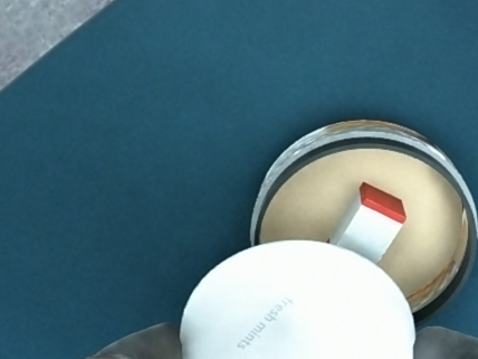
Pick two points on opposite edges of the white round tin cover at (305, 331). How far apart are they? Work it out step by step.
Real span ~ 7.4 cm
Edge pixels: (182, 356), (410, 310)
Span in the image = sqrt((410 - 182)**2 + (356 - 310)**2) = 233 px
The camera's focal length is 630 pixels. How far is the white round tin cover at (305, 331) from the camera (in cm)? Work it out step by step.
Depth = focal length * real span / span in the image = 630 * 7.4 / 233 = 20.0 cm
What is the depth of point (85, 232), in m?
0.230
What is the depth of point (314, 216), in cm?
22.5
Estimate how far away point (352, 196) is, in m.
0.222
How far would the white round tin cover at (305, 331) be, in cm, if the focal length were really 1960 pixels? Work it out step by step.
Depth = focal length * real span / span in the image = 1960 * 7.4 / 233 = 62.2 cm
